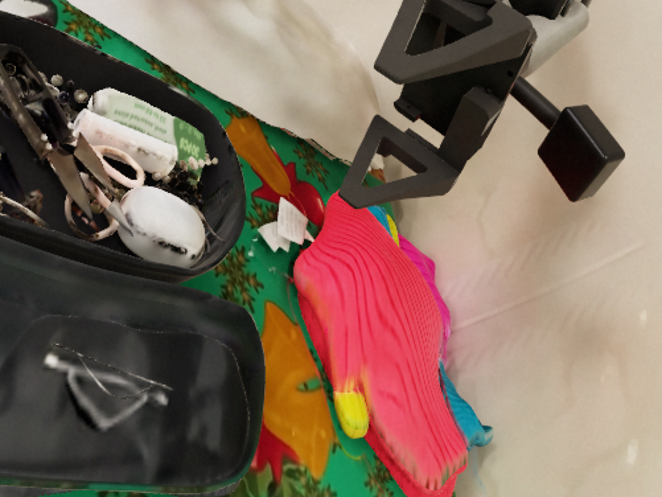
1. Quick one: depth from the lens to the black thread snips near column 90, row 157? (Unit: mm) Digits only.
224
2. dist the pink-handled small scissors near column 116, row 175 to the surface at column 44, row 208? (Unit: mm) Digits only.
40
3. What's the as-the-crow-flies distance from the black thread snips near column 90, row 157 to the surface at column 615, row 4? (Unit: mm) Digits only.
546
